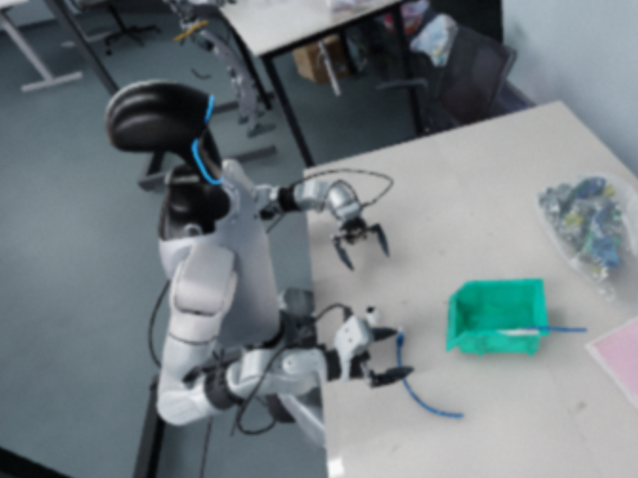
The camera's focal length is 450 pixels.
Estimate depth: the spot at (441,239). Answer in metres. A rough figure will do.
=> 1.0 m
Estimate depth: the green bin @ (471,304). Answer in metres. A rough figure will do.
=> 0.8 m
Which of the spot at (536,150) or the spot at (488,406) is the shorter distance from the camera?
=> the spot at (488,406)
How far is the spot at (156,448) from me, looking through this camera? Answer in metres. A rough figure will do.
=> 1.7 m
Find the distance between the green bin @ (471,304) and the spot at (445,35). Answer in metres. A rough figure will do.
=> 1.8 m
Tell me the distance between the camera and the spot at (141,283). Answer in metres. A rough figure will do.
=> 2.6 m
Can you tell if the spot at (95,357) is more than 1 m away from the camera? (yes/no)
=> yes
